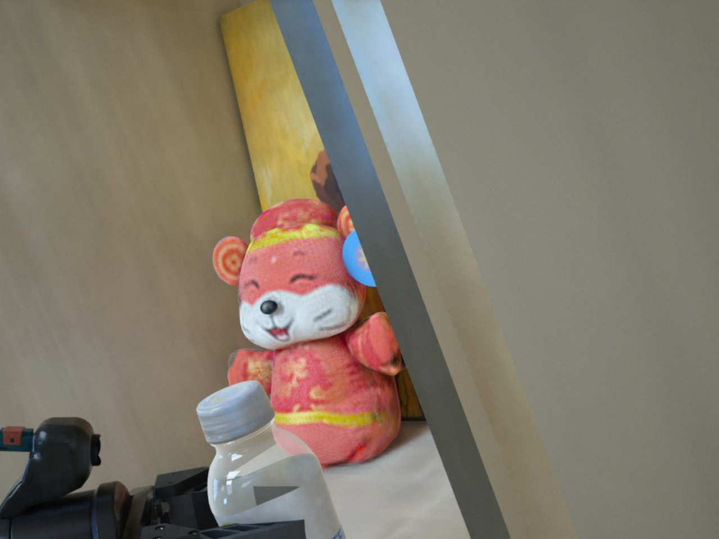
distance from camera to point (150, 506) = 78.0 centimetres
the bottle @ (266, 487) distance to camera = 70.8 centimetres
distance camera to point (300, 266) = 108.9 centimetres
